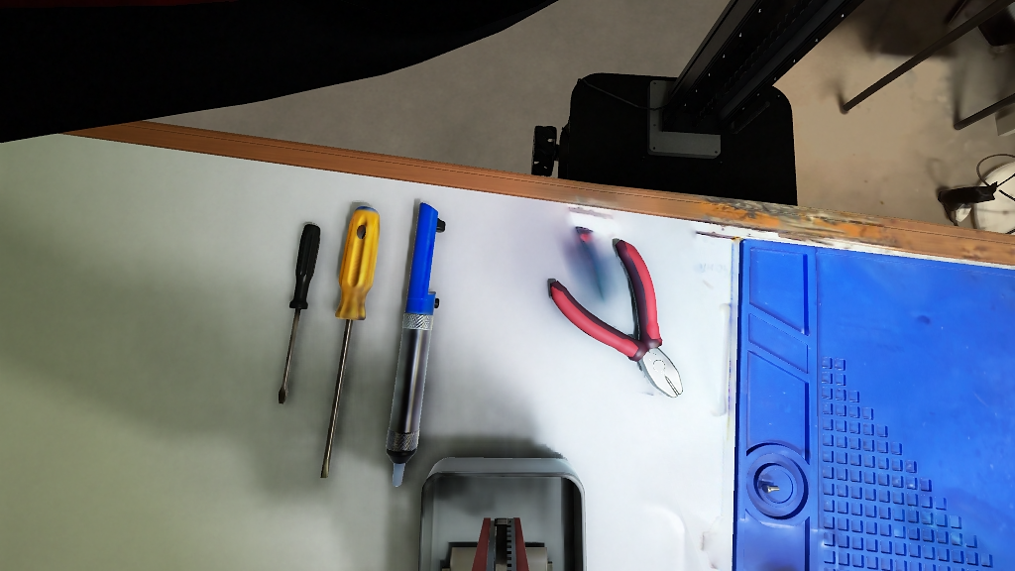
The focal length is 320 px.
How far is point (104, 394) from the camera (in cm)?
21.8
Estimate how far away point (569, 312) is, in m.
0.215
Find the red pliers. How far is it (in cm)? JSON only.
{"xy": [637, 348], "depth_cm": 21.0}
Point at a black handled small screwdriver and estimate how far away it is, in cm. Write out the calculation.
Pixel: (304, 253)
Edges: (282, 404), (312, 224)
Size in pixels = sqrt((312 - 282)^2 + (404 - 224)^2) = 182 px
Real size ≈ 12.1 cm
Distance from the camera = focal length * real size / size in pixels = 320 * 12.1 / 182 = 21.3 cm
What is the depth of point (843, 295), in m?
0.225
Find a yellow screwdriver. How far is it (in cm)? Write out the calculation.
Pixel: (351, 288)
Edges: (326, 477), (367, 206)
Size in pixels = sqrt((367 - 326)^2 + (477 - 206)^2) = 274 px
Real size ≈ 17.4 cm
Distance from the camera = focal length * real size / size in pixels = 320 * 17.4 / 274 = 20.3 cm
